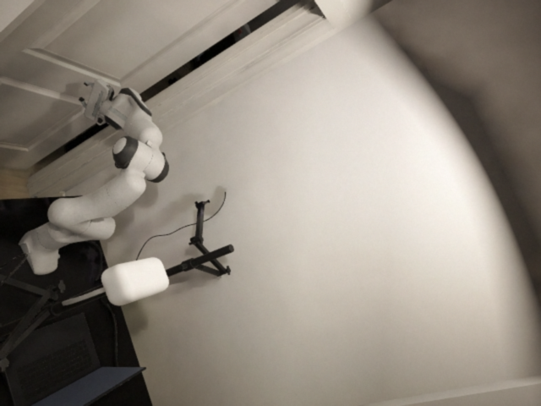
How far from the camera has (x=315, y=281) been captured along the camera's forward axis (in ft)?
5.395

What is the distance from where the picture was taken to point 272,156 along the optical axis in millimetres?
1834

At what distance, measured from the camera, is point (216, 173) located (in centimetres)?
197.4

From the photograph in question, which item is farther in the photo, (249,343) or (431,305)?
(249,343)

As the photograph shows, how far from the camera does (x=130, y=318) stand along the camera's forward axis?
2.106 metres

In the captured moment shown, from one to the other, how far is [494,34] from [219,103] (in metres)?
1.222

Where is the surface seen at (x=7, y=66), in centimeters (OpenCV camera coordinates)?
(-105.8, -54.8, 161.2)

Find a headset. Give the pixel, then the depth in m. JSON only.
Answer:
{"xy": [121, 286], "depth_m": 0.981}

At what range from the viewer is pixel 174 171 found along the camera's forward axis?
6.930 feet

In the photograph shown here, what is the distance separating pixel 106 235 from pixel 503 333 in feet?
4.737

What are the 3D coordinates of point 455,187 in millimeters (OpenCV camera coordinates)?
(664, -56, 1443)

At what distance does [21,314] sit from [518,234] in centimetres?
176.5

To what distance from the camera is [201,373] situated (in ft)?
6.049

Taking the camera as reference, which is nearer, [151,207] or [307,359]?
[307,359]

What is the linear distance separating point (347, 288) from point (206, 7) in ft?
4.201

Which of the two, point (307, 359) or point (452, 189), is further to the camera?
point (307, 359)

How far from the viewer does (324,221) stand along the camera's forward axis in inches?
65.58

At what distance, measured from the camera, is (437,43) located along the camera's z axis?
1550mm
